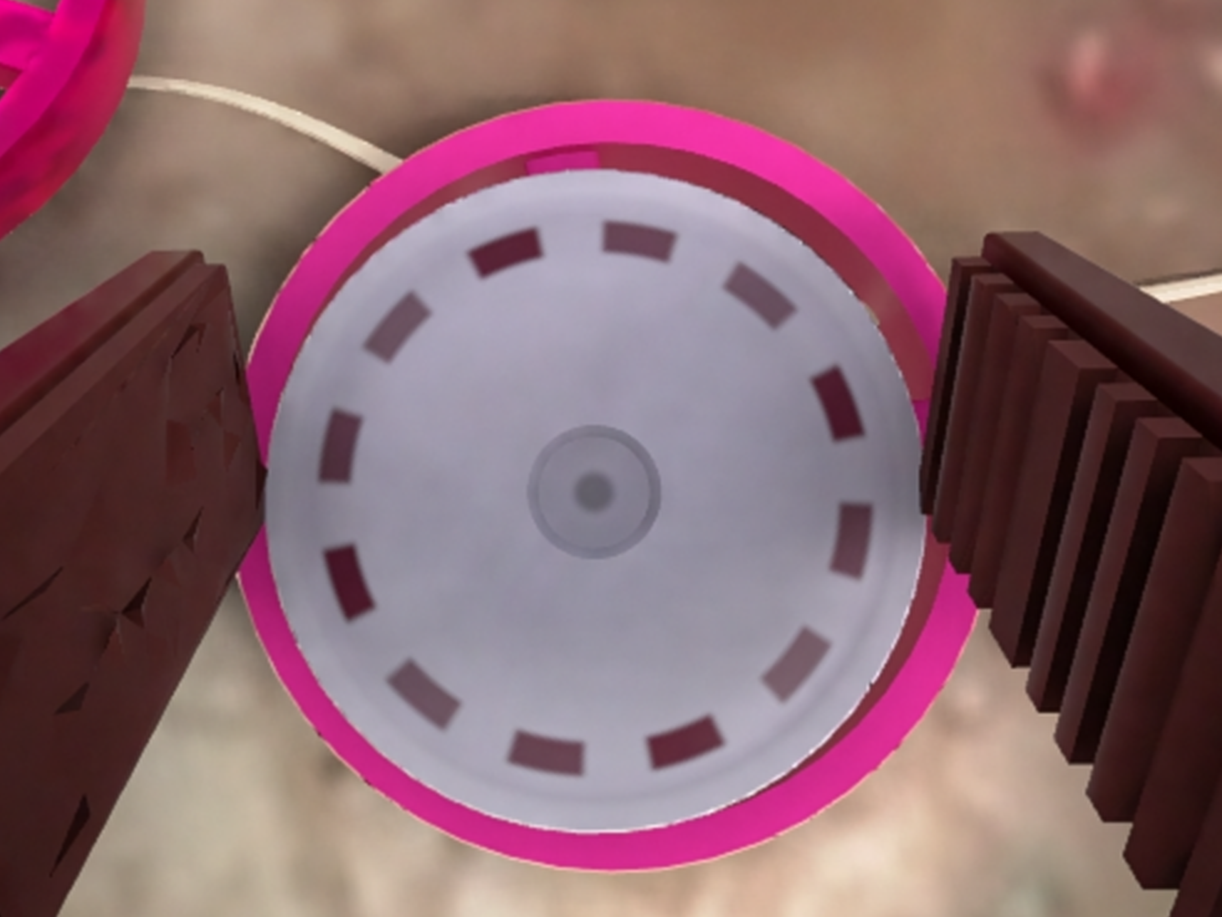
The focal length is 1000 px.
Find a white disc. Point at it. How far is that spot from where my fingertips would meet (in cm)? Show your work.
Where the fingertips would meet: at (592, 385), depth ≈ 7.7 cm
White disc: at (674, 406), depth ≈ 7.5 cm
Ahead = object depth − fingertip depth = 7.5 − 7.7 = -0.2 cm
Right of the fingertips ≈ 0.6 cm
Down from the fingertips ≈ 0.2 cm
Straight-line distance = √(ahead² + right² + down²) = √((-0.2)² + 0.6² + 0.2²) = 0.7 cm
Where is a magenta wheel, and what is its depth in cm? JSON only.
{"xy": [60, 95], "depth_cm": 8.2}
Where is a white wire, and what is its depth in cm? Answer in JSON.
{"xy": [1220, 284], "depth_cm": 8.9}
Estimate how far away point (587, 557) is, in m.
0.07
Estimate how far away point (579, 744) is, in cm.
7.7
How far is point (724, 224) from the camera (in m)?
0.08
